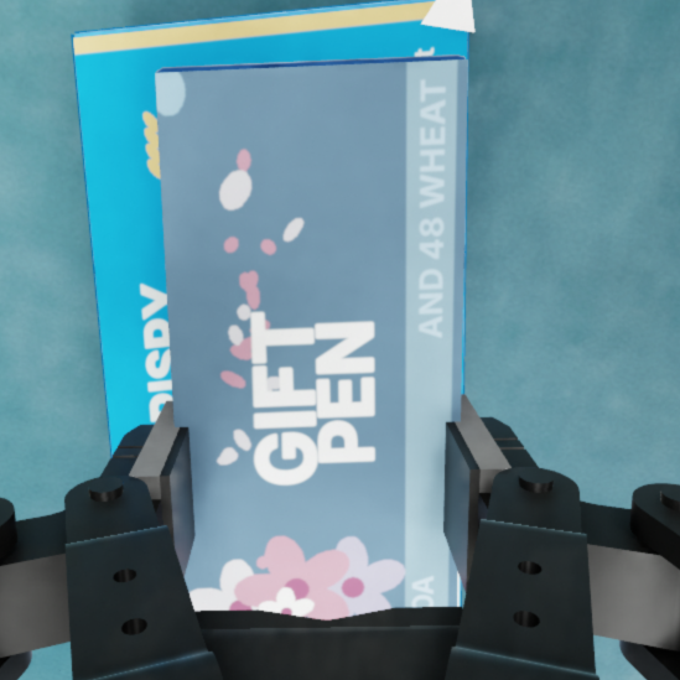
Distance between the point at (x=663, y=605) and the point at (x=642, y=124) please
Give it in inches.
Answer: approx. 7.0 inches
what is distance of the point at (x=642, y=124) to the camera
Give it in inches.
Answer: approx. 9.5 inches
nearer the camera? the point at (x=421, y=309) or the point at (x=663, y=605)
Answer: the point at (x=663, y=605)
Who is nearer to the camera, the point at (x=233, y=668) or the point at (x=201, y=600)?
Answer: the point at (x=233, y=668)
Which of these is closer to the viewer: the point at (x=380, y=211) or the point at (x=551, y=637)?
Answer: the point at (x=551, y=637)
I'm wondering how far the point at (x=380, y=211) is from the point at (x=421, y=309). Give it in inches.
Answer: approx. 0.7 inches
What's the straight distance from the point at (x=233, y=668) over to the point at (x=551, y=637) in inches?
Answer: approx. 1.2 inches
